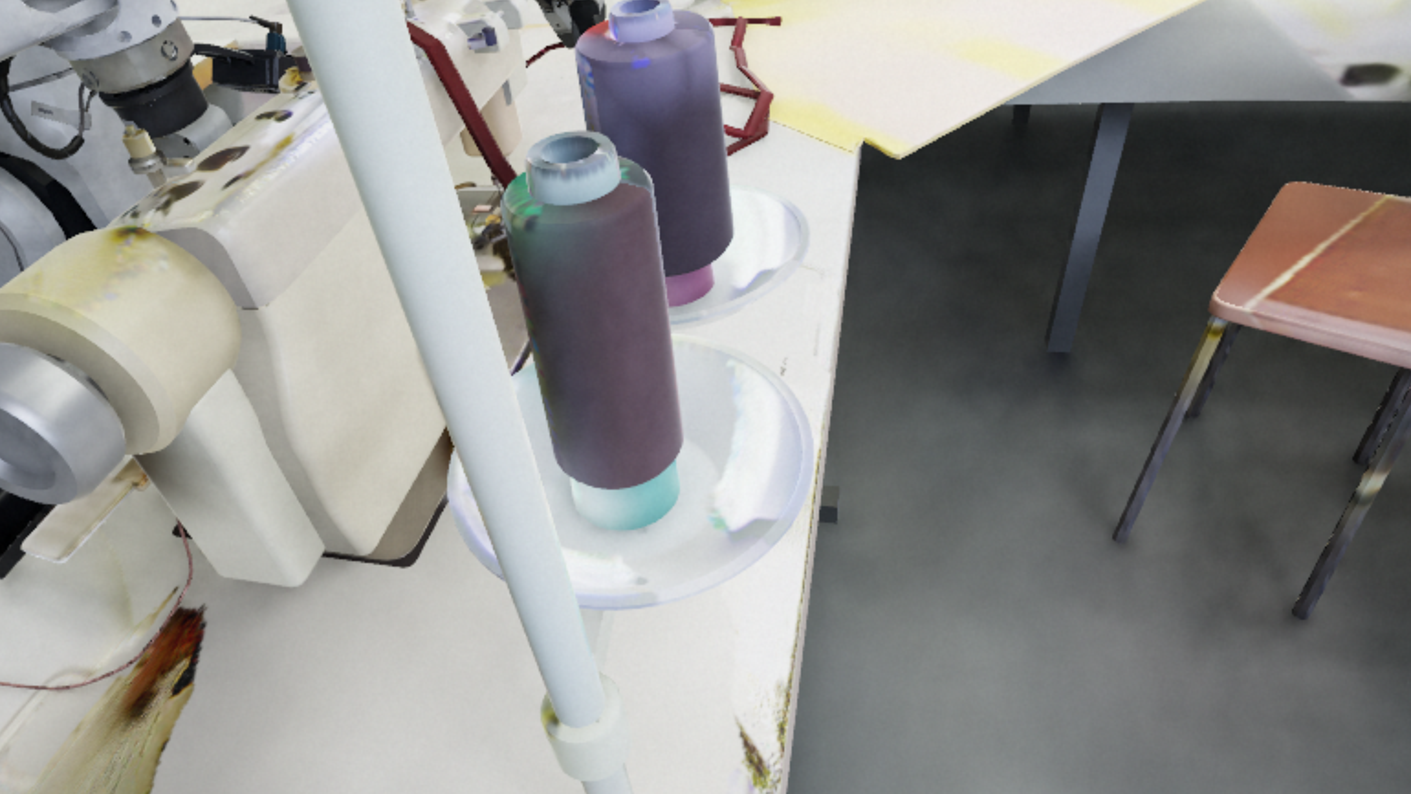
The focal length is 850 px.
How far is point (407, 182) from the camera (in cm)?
13.9
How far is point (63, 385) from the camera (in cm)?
37.3
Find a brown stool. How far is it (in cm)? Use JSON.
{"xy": [1314, 266], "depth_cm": 101.6}
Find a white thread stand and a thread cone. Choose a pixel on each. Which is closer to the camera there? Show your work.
White thread stand: pixel (345, 0), depth ≈ 12.0 cm
Thread cone: pixel (578, 329), depth ≈ 24.2 cm
Compare the depths: 12.0 < 24.2
Closer: white thread stand
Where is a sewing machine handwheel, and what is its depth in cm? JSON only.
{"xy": [2, 433], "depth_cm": 38.3}
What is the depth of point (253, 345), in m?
0.462
